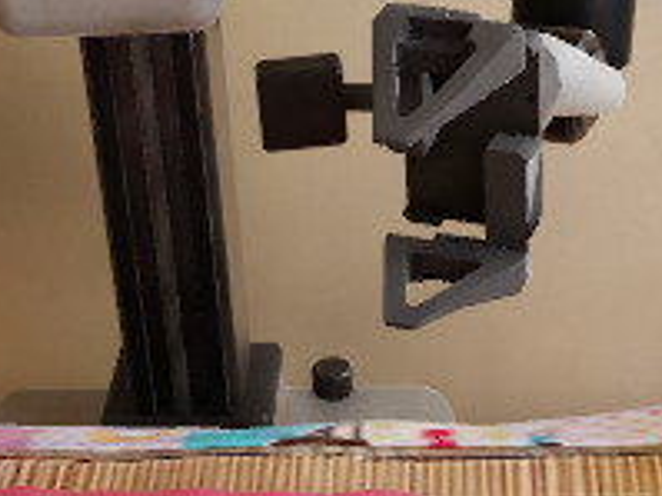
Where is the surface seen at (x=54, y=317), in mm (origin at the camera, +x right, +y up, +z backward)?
(-296, -75, -1811)

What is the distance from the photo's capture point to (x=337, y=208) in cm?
172.5

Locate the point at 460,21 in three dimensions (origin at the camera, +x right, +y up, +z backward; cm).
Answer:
(5.4, 9.6, -74.5)

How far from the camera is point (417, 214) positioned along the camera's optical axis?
0.83m

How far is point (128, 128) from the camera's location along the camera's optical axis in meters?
1.39

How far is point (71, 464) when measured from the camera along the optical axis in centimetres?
106.6

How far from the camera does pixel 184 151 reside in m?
1.38

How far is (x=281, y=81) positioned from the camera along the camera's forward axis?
2.693 ft

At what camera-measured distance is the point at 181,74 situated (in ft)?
4.42

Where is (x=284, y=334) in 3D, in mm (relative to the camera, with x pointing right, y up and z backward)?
(-50, -91, -1805)

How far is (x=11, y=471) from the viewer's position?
3.481 ft

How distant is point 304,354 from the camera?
181.7cm
